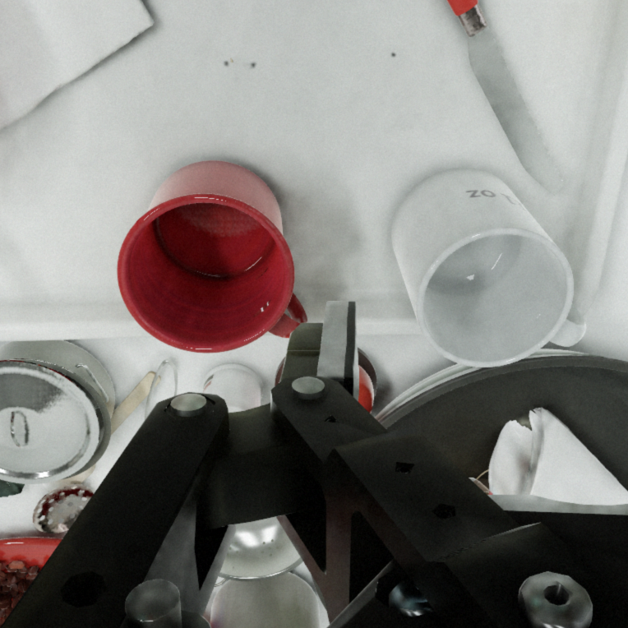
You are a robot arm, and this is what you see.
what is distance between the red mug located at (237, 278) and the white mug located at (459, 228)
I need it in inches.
Approximately 6.1 in.
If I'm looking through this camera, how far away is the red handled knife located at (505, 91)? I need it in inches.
I'd estimate 16.6 in.
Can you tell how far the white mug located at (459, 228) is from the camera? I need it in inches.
The white mug located at (459, 228) sits about 14.7 in away.
